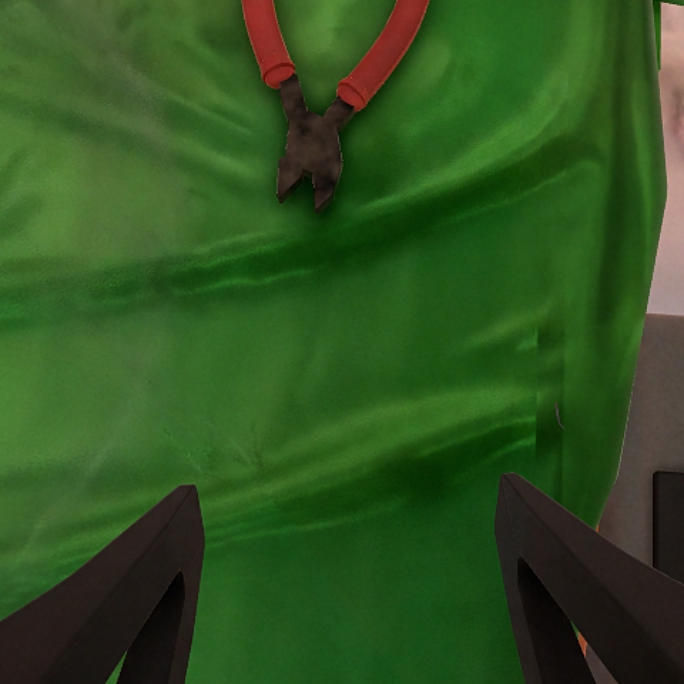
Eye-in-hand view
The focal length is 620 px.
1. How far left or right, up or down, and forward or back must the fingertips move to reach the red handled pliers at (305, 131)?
Shift 0.017 m left, 0.026 m up and 0.239 m forward.
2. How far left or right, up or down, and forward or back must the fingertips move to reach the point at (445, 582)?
Shift 0.044 m right, 0.160 m down and 0.117 m forward.
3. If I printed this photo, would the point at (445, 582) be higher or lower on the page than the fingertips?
In the photo, the point at (445, 582) appears lower than the fingertips.
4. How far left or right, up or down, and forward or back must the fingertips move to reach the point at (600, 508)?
Shift 0.125 m right, 0.139 m down and 0.140 m forward.
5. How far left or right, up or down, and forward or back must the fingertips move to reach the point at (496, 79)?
Shift 0.085 m right, 0.048 m up and 0.267 m forward.
